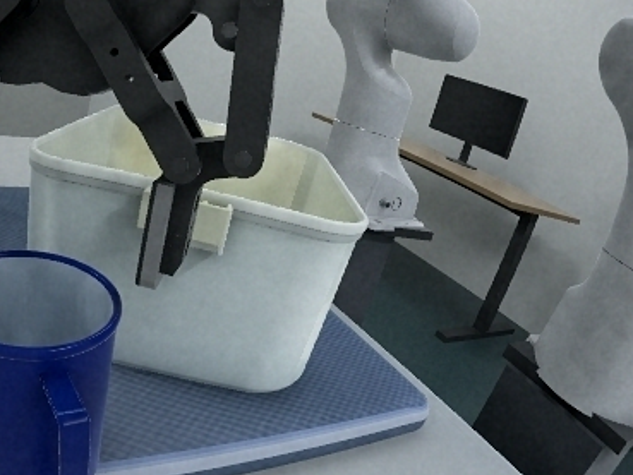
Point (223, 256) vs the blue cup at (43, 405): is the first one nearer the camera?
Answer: No.
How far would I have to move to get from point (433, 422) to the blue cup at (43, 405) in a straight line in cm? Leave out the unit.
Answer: 29.7
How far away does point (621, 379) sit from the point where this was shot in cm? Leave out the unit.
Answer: 43.3
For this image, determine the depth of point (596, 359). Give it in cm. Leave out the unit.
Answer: 44.6
